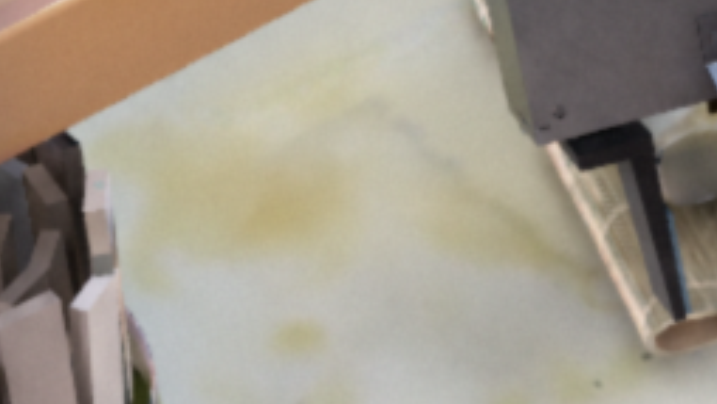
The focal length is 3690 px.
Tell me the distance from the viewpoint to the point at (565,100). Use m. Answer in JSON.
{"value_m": 1.25}

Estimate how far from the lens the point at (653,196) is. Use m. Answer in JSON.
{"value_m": 1.27}

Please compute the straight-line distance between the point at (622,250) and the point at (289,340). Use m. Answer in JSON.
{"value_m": 0.13}

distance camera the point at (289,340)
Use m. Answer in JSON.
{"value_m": 1.40}

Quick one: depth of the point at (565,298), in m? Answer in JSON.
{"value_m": 1.39}

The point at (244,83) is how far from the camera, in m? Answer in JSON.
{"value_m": 1.52}

